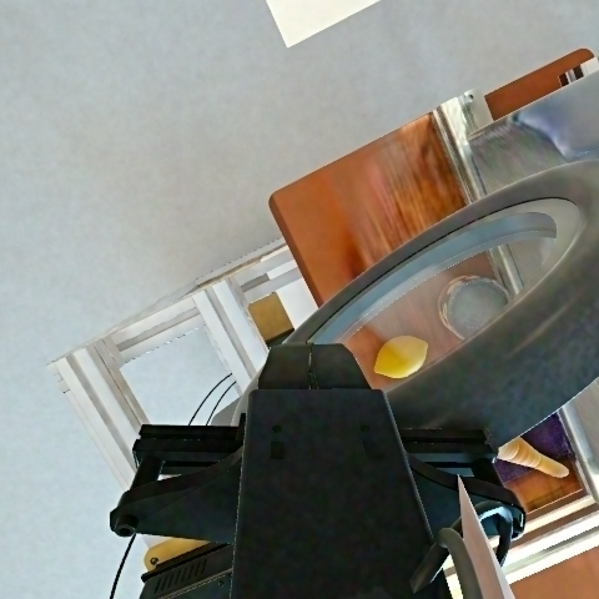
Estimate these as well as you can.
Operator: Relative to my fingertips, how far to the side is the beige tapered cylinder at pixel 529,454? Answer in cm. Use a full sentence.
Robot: Measured sideways from the fingers, the position of the beige tapered cylinder at pixel 529,454 is 23.6 centimetres right.
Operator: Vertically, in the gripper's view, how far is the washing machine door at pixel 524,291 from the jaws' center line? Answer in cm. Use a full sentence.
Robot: The vertical component of the washing machine door at pixel 524,291's offset from the gripper axis, in the wrist image, is 2.3 centimetres up.
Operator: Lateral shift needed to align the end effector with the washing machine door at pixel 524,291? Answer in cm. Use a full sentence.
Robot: The lateral offset of the washing machine door at pixel 524,291 from the gripper fingertips is 8.0 centimetres right.
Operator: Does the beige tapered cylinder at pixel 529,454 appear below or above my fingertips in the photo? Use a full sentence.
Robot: In the photo, the beige tapered cylinder at pixel 529,454 is below the fingertips.
